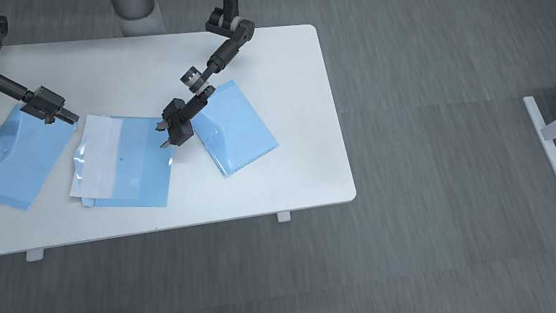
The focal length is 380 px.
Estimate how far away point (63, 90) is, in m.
1.433
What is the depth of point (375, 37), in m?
2.671
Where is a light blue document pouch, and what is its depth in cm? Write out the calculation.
Position in the image: (236, 124)
Endpoints: (203, 145), (255, 111)
Size in pixels = √((255 - 203)² + (145 - 111)²) = 62 px
Physical size ≈ 23.9 cm
Distance from the camera = focal length · physical size / size in pixels = 380 · 23.9 / 62 = 146.5 cm
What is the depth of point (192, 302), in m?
1.884
